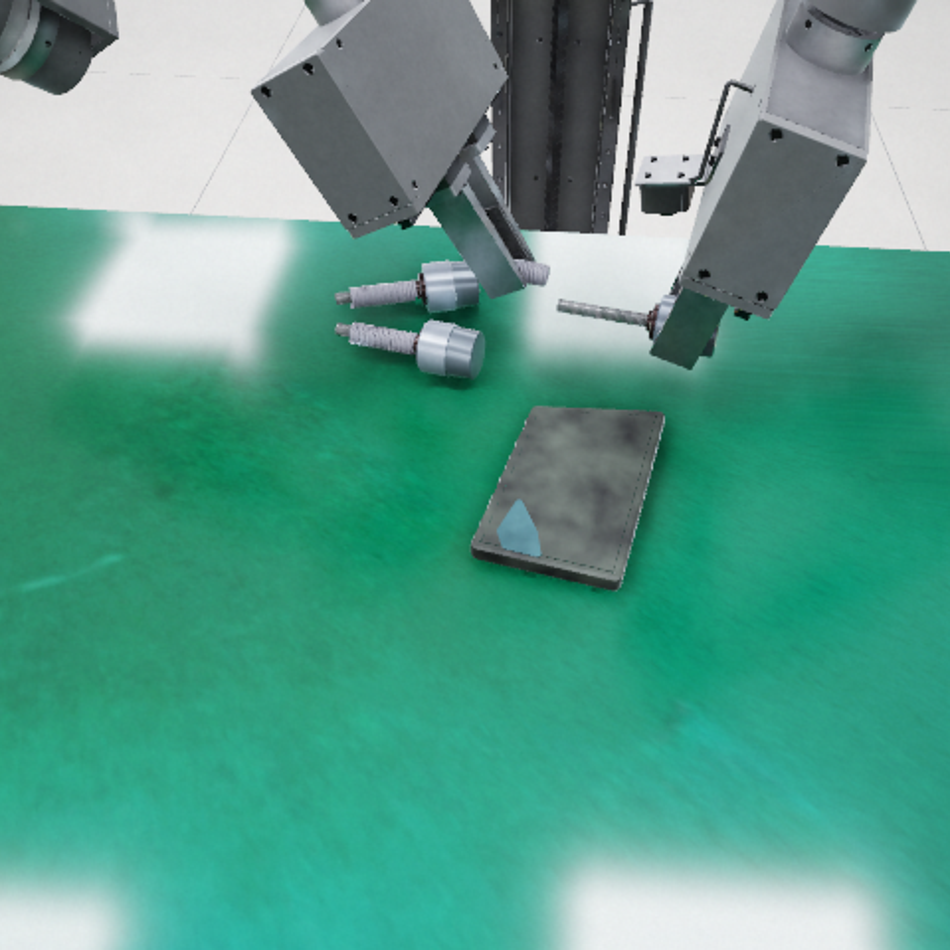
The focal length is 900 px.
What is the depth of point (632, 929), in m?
0.35
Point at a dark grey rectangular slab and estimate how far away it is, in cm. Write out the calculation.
Location: (567, 521)
Opposite edges: (505, 468), (640, 504)
Apparent span = sqrt((640 - 505)**2 + (504 - 468)**2) = 140 px
Actual span ~ 7.6 cm
Depth = focal length * actual span / apparent span = 900 * 7.6 / 140 = 48.9 cm
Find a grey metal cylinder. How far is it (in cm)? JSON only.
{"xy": [626, 317], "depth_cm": 51.2}
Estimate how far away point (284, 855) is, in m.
0.37
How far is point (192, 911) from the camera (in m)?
0.35
